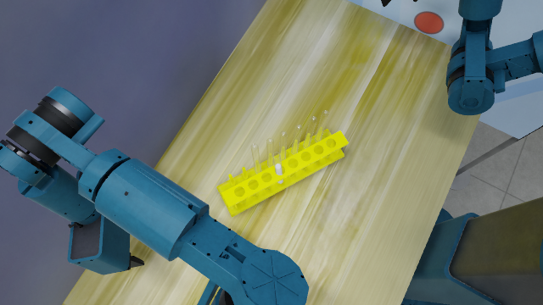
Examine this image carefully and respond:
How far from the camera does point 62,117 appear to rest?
0.392m

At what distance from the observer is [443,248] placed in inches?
29.34

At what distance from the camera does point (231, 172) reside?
0.866m

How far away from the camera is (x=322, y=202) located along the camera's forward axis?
0.842 m

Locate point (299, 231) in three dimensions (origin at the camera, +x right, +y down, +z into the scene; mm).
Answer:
(63, 177, 821)

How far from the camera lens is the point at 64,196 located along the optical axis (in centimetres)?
43.6

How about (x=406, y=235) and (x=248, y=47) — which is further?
(x=248, y=47)

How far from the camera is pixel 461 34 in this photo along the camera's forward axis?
69.3 centimetres

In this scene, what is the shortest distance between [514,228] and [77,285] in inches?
32.59

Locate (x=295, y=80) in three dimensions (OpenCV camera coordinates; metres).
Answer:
(0.062, -0.185, 0.948)

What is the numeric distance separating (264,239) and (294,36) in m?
0.541

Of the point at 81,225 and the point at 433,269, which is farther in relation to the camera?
the point at 433,269

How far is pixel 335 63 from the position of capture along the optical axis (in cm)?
96.6

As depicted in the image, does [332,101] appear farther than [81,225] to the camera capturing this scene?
Yes

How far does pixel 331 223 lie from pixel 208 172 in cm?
30.7

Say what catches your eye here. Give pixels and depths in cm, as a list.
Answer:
- yellow test tube rack (327, 153): 78.8 cm
- empty test tube (318, 135): 83.2 cm

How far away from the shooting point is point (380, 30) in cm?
100.1

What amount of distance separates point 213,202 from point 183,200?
48.5 centimetres
